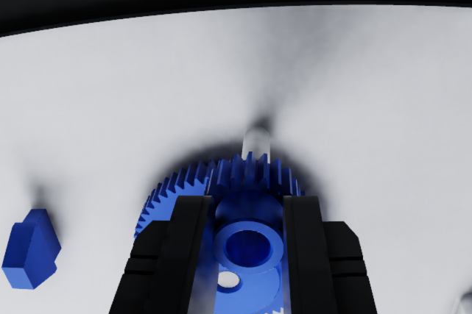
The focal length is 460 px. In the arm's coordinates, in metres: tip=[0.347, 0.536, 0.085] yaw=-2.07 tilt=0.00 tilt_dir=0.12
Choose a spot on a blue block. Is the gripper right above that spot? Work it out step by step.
Blue block: pixel (25, 260)
Going straight down, the gripper lands at: (252, 171)
Gap right in the picture: about -0.072 m
Gap up in the picture: about -0.030 m
Picture right, in the arm's axes = (cos(yaw), sin(yaw)) = (cos(-2.07), sin(-2.07)) = (-0.479, -0.878)
Picture up, in the arm's axes = (-sin(yaw), cos(yaw)) = (0.878, -0.479)
Move = gap right * picture right + gap up * picture up = -0.072 * (-0.479, -0.878) + (-0.030) * (0.878, -0.479) = (0.008, 0.078) m
New position = tip + move = (0.347, 0.536) + (0.008, 0.078) = (0.355, 0.614) m
Length of the move = sqrt(0.008^2 + 0.078^2) = 0.078 m
Lined up (within 0.02 m)? 0.078 >= 0.02, so no
